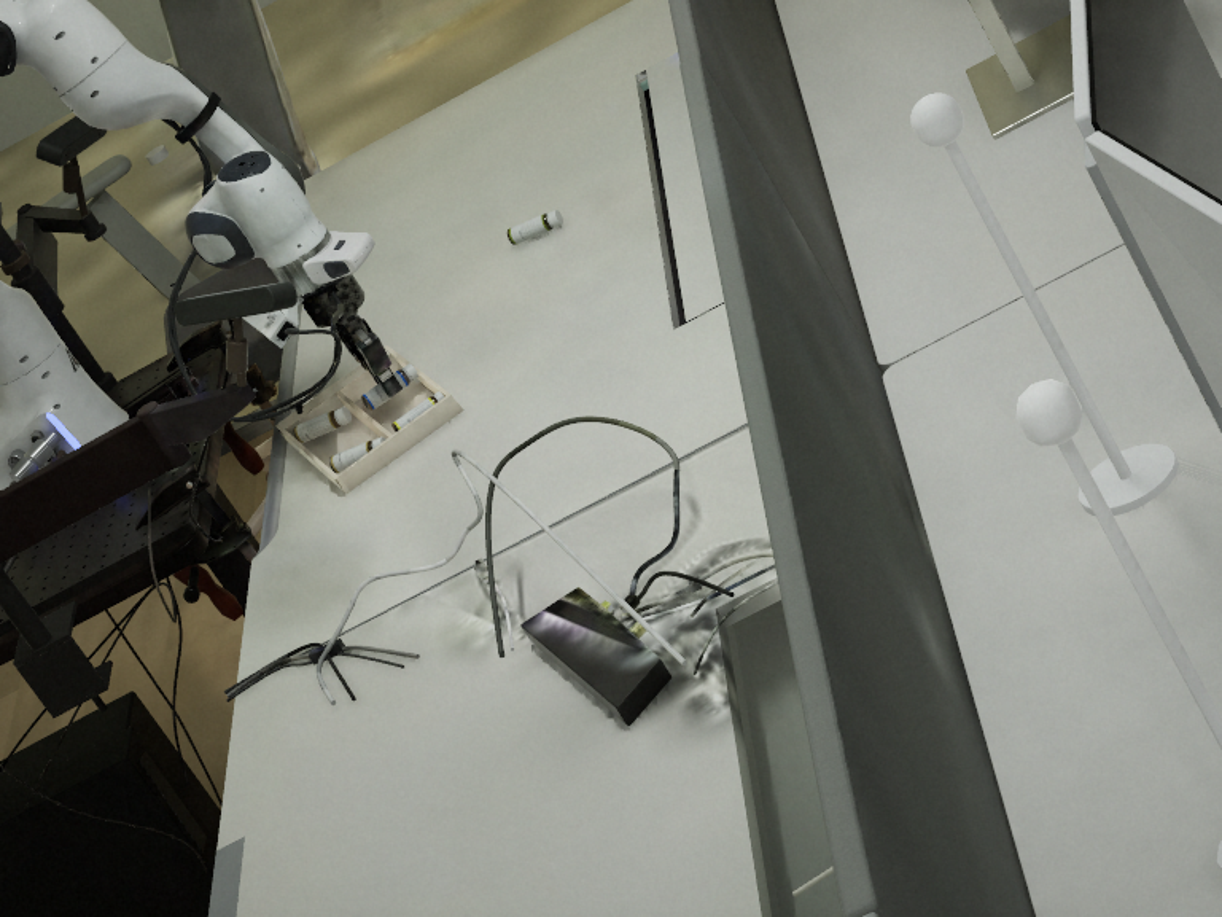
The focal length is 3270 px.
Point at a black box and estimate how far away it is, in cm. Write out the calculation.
Pixel: (632, 674)
Edge pixels: (573, 678), (621, 622)
Size in pixels = sqrt((621 - 573)**2 + (678 - 622)**2) = 74 px
Actual size ~ 7.6 cm
Depth = focal length * actual size / size in pixels = 3270 * 7.6 / 74 = 335.8 cm
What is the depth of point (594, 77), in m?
4.89
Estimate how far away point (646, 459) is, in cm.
369.4
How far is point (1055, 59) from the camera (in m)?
4.01
